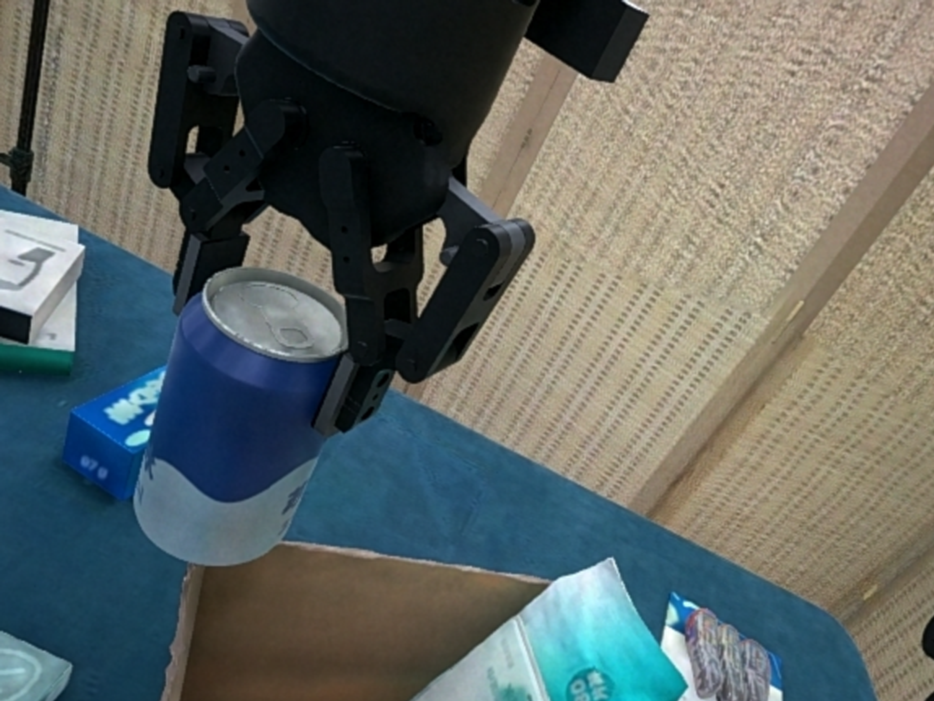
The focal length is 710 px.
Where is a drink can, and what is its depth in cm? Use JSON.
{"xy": [230, 430], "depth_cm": 24.9}
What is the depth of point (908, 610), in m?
1.19
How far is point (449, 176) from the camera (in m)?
0.22
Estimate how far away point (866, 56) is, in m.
0.83
